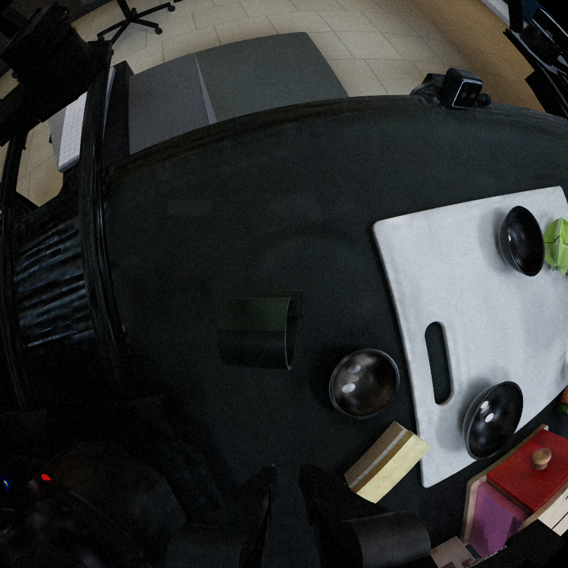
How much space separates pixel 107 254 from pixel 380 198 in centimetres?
25.4

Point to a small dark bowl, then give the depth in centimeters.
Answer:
[365, 370], 20.7 centimeters

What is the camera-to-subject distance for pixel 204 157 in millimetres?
219

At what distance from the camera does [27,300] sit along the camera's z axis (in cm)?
20.5

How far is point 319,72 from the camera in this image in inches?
41.57

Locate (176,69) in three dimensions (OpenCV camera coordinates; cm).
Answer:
(-27.9, -56.9, 50.5)

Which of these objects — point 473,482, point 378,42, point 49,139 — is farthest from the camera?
point 378,42

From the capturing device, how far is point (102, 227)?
0.21 metres

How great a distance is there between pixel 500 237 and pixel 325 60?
143.6cm

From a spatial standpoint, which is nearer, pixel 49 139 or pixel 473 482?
pixel 473 482

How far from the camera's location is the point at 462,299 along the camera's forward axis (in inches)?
8.14

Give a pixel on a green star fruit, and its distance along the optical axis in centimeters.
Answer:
(565, 239), 18.3 centimeters

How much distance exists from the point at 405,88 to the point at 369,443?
1591 mm

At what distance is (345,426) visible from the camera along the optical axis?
0.20m

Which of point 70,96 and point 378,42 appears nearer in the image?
point 70,96

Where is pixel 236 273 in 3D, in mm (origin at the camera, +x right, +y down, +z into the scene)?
(-38, -9, 212)

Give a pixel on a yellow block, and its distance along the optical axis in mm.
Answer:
[368, 481], 169 mm

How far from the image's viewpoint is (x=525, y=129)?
0.780 feet

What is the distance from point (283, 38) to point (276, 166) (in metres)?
1.57

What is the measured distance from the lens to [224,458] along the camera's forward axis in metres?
0.20
